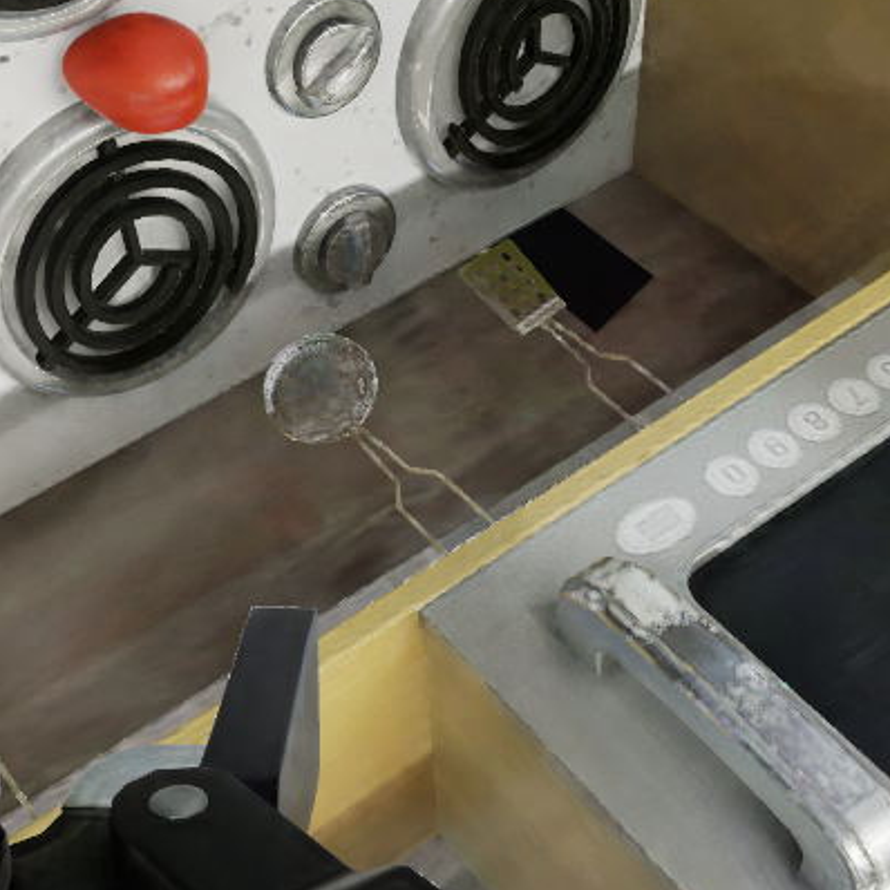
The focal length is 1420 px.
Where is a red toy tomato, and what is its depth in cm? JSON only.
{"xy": [133, 88], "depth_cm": 48.0}
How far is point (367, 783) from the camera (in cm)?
42.3
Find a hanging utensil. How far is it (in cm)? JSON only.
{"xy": [336, 401], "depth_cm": 56.9}
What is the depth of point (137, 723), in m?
0.54
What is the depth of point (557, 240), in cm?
71.0
